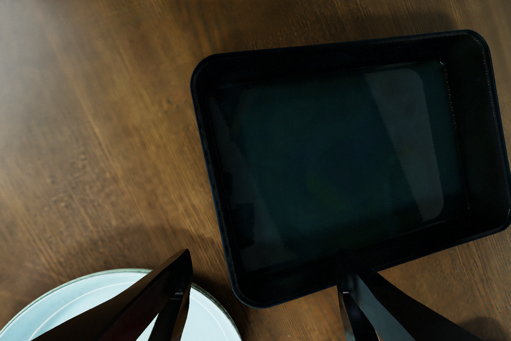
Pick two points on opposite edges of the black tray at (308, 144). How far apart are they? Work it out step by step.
Real size ≈ 18.8 cm
Edge pixels: (334, 42), (380, 270)
Size in the image = √((380 − 334)² + (270 − 42)²) = 233 px
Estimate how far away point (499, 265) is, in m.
0.28
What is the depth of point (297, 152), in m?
0.22
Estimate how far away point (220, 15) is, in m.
0.22
